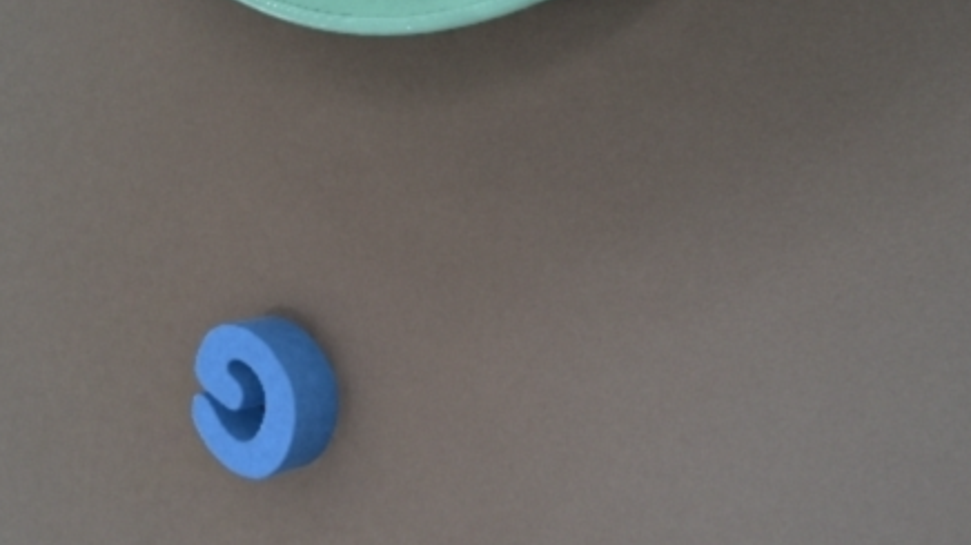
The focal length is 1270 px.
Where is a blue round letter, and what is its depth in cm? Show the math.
Pixel: (299, 377)
Endpoints: (251, 320), (277, 473)
Size in the image = sqrt((277 - 251)**2 + (473 - 320)**2) = 155 px
Physical size ~ 3.1 cm
Distance = focal length * physical size / size in the image = 1270 * 3.1 / 155 = 25.4 cm
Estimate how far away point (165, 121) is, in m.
0.274
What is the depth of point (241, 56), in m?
0.254
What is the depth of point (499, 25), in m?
0.210
